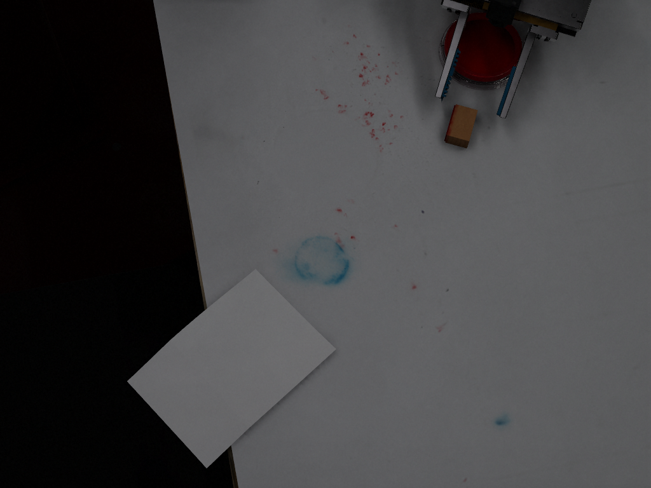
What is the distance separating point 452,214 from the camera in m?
0.95

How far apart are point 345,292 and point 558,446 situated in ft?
0.73

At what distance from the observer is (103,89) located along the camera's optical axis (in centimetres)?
144.4

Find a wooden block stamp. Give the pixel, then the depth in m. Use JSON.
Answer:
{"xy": [465, 122], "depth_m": 0.973}

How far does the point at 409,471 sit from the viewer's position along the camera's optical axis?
862 mm

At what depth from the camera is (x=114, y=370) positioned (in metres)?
1.07

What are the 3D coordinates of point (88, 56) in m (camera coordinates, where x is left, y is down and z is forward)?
(0.334, -0.264, 1.464)

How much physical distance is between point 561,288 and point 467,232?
0.321 feet

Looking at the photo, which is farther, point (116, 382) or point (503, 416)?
point (116, 382)

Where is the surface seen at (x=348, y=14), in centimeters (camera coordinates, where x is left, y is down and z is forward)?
(-2.2, -22.8, 103.0)

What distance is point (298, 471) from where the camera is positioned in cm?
85.9

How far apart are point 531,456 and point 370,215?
10.07 inches

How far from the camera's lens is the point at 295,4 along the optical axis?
3.383 ft

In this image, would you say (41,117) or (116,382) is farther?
(41,117)

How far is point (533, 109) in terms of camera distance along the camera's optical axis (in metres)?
1.00

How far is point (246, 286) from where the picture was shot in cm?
91.6

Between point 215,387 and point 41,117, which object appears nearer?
point 215,387

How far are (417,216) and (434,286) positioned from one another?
2.72 inches
